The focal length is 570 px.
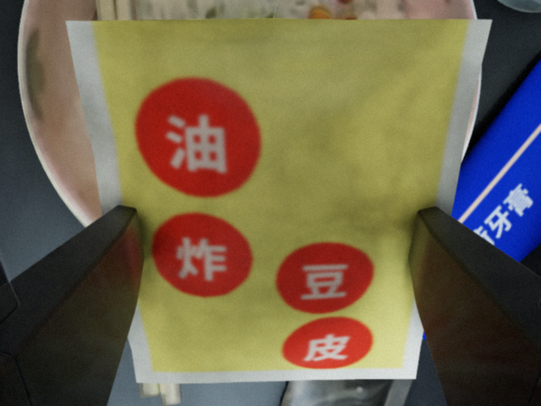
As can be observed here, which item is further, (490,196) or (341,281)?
(490,196)

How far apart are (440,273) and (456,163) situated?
0.022 metres

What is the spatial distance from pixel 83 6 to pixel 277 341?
14.4 centimetres

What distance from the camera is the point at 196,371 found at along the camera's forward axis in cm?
14.0

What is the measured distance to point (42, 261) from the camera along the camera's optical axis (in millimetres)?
91

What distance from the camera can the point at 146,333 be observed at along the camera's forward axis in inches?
5.23

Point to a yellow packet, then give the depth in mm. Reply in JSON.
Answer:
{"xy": [293, 122], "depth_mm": 100}

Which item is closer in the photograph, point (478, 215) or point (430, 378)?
point (478, 215)

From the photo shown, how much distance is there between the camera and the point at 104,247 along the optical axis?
0.096 meters

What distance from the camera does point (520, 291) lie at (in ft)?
0.272

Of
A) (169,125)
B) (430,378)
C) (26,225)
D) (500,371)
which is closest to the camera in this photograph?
(500,371)

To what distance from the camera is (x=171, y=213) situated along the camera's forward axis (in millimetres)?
111

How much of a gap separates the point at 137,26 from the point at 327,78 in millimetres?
33

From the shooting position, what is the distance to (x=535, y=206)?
0.254m

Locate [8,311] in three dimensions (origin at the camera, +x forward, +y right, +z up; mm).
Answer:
(78, -36, -15)

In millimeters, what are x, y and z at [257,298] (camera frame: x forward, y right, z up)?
(121, -3, -20)

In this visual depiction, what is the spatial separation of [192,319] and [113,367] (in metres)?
0.027

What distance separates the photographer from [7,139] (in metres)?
0.239
